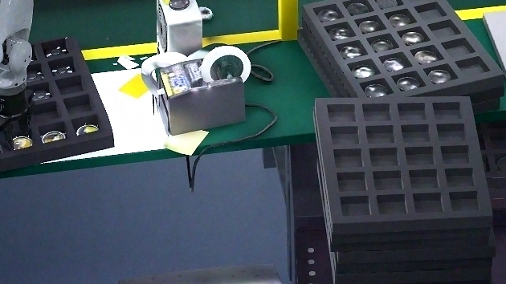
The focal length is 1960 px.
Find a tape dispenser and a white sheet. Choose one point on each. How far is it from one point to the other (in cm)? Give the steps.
Tape dispenser: pixel (206, 95), depth ≈ 441.9 cm
White sheet: pixel (135, 137), depth ≈ 445.8 cm
Gap in the image plane ≈ 18.9 cm
Depth gap = 445.8 − 441.9 = 3.9 cm
Total distance = √(gap in the image plane² + depth gap²) = √(18.9² + 3.9²) = 19.3 cm
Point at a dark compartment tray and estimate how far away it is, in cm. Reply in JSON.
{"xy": [78, 99], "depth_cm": 452.0}
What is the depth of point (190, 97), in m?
4.41
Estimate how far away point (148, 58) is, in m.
4.69
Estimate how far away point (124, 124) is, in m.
4.49
